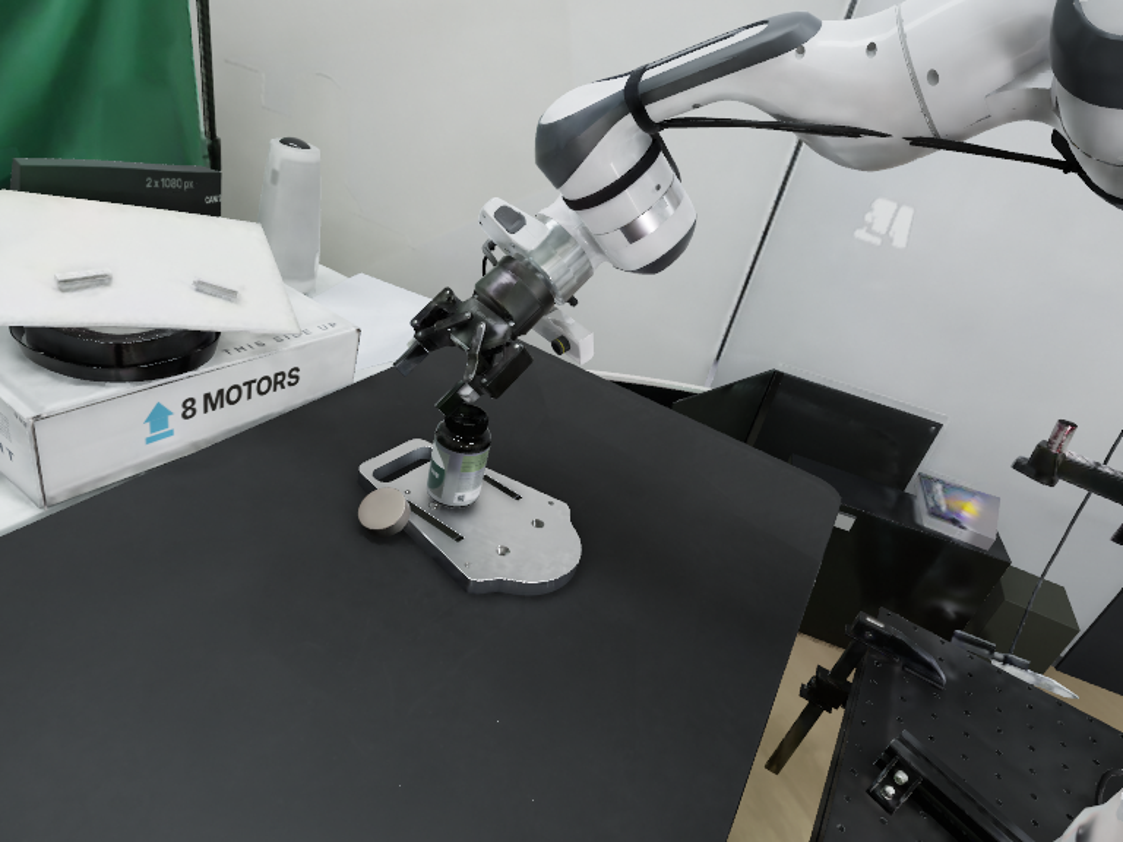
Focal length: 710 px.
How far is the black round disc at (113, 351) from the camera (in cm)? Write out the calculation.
True size: about 5.3 cm
Edge pixels: (113, 382), (114, 333)
Size in pixels = sqrt((114 - 113)^2 + (382 - 333)^2) = 49 px
Depth = focal length * true size / size in pixels = 710 * 5.3 / 49 = 76.8 cm
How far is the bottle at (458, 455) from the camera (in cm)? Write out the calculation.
True size: about 12.2 cm
Edge pixels: (448, 506), (470, 403)
Size in pixels = sqrt((470 - 448)^2 + (506 - 403)^2) = 105 px
Depth = focal length * true size / size in pixels = 710 * 12.2 / 105 = 82.5 cm
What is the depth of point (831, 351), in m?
1.85
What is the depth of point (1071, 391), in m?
1.72
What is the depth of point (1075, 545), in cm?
187.2
